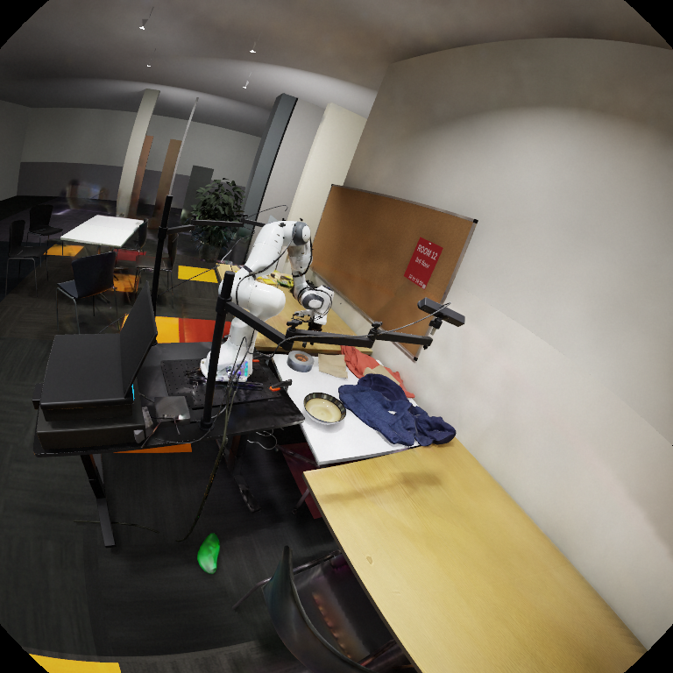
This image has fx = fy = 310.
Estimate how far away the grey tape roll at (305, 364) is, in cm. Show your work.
Real size ≈ 14.4 cm
Edges: (287, 357), (312, 365)
Size in the image = √((312 - 287)² + (365 - 357)²) = 26 px
Distance = focal length · real size / size in the image = 310 · 14.4 / 26 = 171.7 cm
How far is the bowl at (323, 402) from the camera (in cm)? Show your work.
Real size ≈ 18.9 cm
Edges: (304, 408), (346, 408)
Size in the image = 346 - 304 = 42 px
Distance = focal length · real size / size in the image = 310 · 18.9 / 42 = 139.5 cm
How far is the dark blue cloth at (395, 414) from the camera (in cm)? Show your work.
Real size ≈ 51.3 cm
Edges: (355, 384), (435, 444)
Size in the image = √((435 - 355)² + (444 - 384)²) = 100 px
Distance = focal length · real size / size in the image = 310 · 51.3 / 100 = 159.0 cm
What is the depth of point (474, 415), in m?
1.433
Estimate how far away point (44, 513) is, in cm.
85.1
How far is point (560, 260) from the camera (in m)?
1.076
